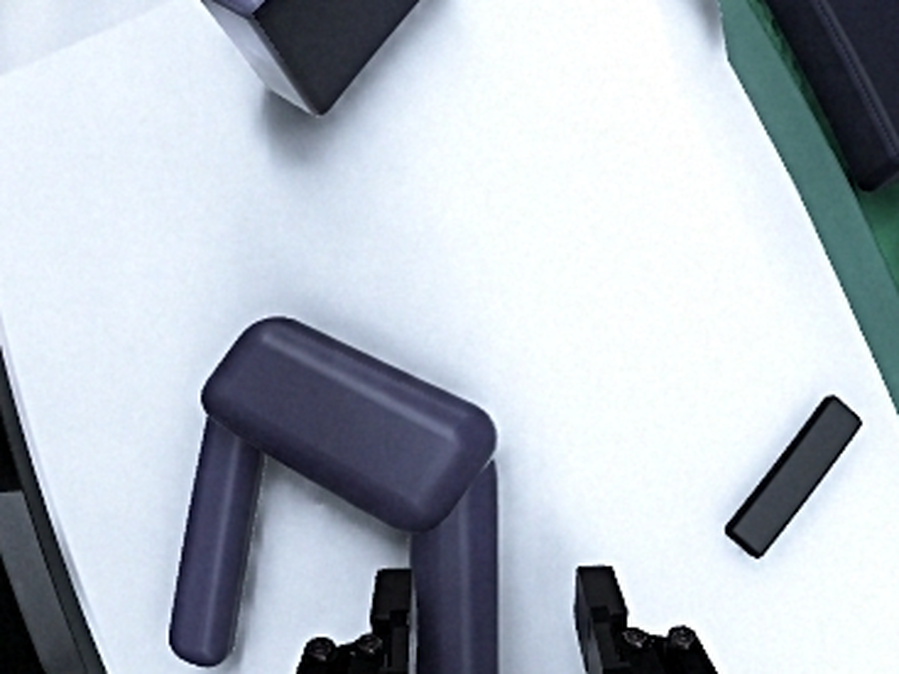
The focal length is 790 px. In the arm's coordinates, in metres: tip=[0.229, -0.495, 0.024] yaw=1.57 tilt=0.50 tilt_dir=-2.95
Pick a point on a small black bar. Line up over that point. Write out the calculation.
Small black bar: at (809, 457)
Spot straight below the gripper: (502, 564)
Error right in the picture ≈ 0.090 m
Error up in the picture ≈ 0.029 m
Picture right, in the arm's axes = (cos(yaw), sin(yaw)) = (cos(1.57), sin(1.57)) = (0.001, 1.000)
Picture up, in the arm's axes = (-sin(yaw), cos(yaw)) = (-1.000, 0.001)
Move = error right × picture right + error up × picture up = 0.090 × (0.001, 1.000) + 0.029 × (-1.000, 0.001) = (-0.029, 0.090) m
Goal = tip + move = (0.229, -0.495) + (-0.029, 0.090) = (0.200, -0.405) m
Distance to move = √((-0.029)² + 0.090²) = 0.095 m
Lined up before the move (within 0.02 m)? 0.095 ≥ 0.02, so no
